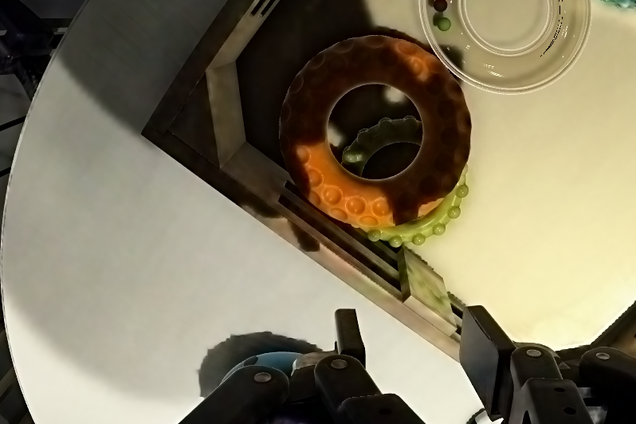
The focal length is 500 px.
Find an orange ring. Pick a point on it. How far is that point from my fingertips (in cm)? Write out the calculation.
Where the fingertips would meet: pixel (411, 327), depth: about 16.8 cm
Orange ring: pixel (341, 200), depth: about 22.5 cm
Ahead = object depth - fingertip depth = 22.5 - 16.8 = 5.7 cm
Right of the fingertips: about -2.1 cm
Down from the fingertips: about -4.6 cm
Distance = sqrt(ahead^2 + right^2 + down^2) = sqrt(5.7^2 + (-2.1)^2 + (-4.6)^2) = 7.6 cm
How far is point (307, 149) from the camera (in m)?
0.22
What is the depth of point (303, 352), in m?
0.31
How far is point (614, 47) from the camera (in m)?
0.22
